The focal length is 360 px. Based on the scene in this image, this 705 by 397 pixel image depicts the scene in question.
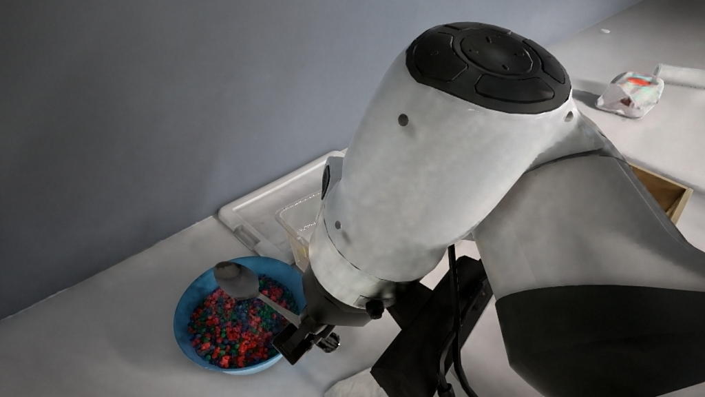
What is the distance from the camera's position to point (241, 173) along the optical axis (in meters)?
0.72

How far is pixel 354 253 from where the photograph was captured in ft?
0.71

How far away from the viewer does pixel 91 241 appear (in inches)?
22.00

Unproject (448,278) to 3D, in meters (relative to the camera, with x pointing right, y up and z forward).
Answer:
(0.078, -0.065, 0.294)

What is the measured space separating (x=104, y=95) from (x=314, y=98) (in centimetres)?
38.8

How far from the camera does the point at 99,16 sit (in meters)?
0.44

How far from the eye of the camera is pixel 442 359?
0.774ft

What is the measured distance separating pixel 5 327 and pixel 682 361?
72.3 centimetres

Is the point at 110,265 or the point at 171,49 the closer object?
the point at 171,49

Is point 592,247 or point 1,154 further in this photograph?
point 1,154

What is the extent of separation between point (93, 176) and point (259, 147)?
0.922ft

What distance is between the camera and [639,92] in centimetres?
116.1

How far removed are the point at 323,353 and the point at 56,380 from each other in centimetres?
33.6

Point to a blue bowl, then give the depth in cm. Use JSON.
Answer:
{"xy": [189, 303], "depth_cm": 49.7}

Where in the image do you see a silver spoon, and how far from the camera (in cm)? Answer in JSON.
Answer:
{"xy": [230, 284], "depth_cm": 48.8}

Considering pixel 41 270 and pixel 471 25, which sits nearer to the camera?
pixel 471 25

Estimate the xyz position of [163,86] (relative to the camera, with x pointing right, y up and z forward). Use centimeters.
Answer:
(-27.5, 16.3, 53.0)

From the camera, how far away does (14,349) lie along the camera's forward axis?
48.5 cm

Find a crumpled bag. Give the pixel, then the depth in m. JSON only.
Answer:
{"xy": [637, 87], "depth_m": 1.167}

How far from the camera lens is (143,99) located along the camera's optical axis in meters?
0.52
